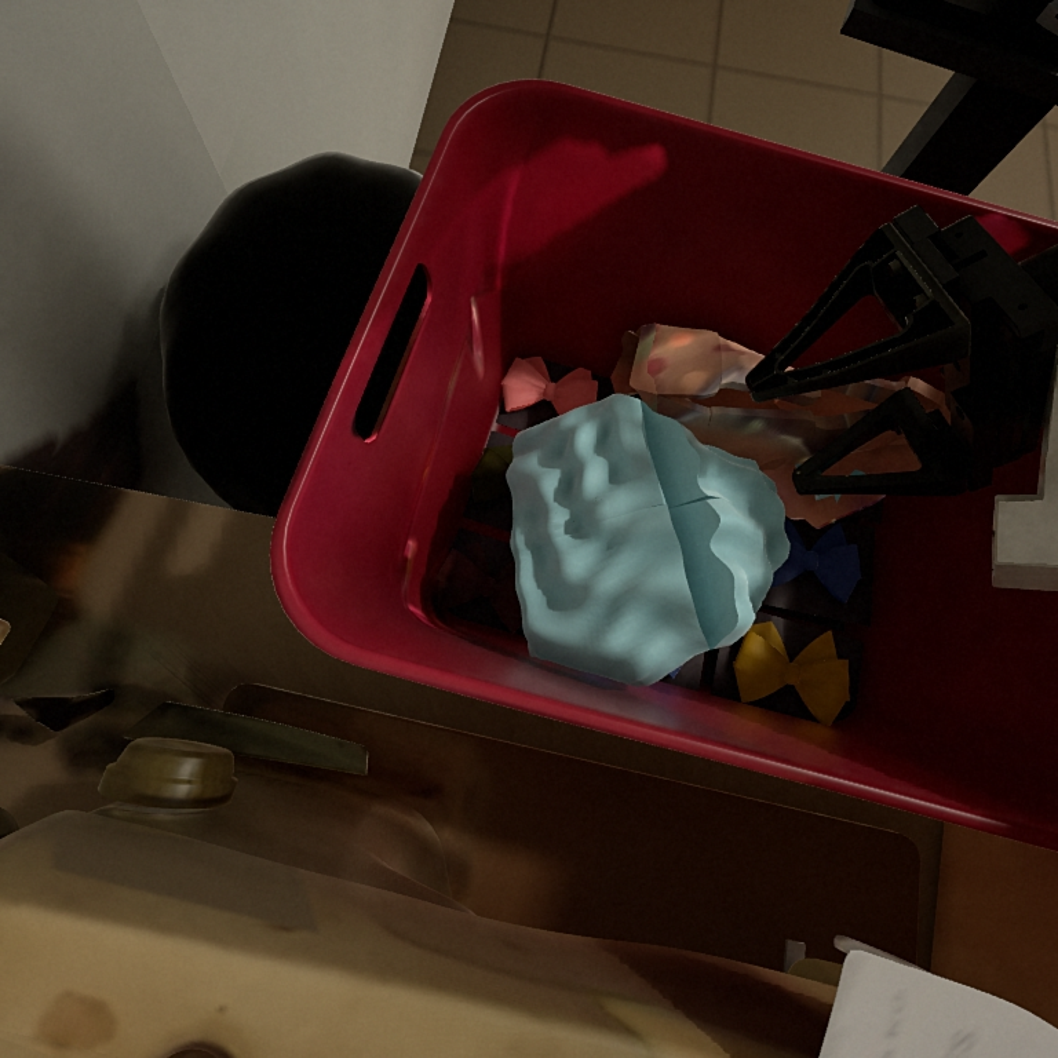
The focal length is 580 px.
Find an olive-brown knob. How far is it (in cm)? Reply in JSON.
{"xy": [149, 777], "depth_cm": 22.7}
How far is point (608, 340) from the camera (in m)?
0.417
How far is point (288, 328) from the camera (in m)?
0.462
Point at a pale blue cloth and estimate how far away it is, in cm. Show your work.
Position in the image: (591, 531)
Opposite edges: (631, 396), (665, 674)
Apparent span = sqrt((665 - 631)**2 + (674 - 396)**2) = 280 px
Real span ~ 14.3 cm
Depth = focal length * real span / apparent span = 580 * 14.3 / 280 = 29.6 cm
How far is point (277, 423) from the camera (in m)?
0.469
